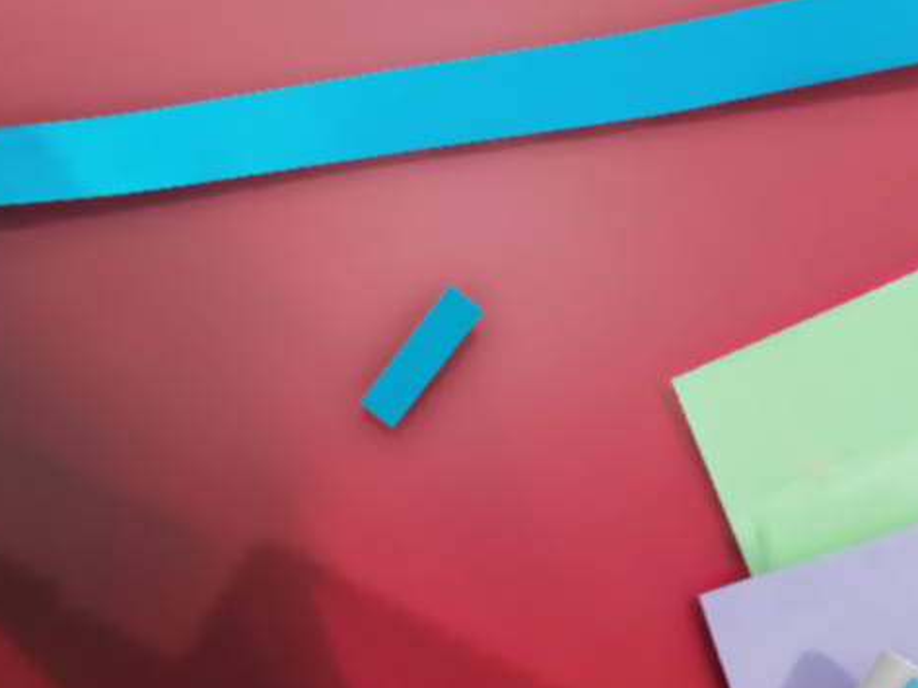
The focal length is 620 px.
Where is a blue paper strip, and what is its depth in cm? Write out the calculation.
Pixel: (438, 111)
Endpoints: (425, 64), (439, 147)
Apparent span = sqrt((439 - 425)**2 + (147 - 64)**2) = 84 px
Actual span ~ 2.1 cm
Distance from the camera = focal length * actual span / apparent span = 620 * 2.1 / 84 = 15.5 cm
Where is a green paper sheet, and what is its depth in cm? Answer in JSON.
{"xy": [870, 461], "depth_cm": 15.4}
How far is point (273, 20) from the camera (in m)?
0.152
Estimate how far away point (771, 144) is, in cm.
15.5
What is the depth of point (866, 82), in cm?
15.6
